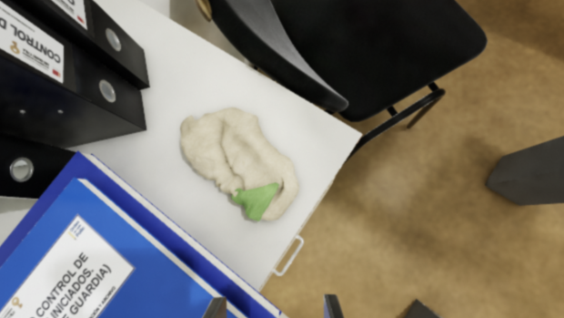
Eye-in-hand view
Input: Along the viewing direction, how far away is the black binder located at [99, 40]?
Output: approximately 35.9 centimetres
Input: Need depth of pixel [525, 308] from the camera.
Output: approximately 92.2 centimetres
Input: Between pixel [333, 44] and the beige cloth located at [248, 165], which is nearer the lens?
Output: the beige cloth located at [248, 165]
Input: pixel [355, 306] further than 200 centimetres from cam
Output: no
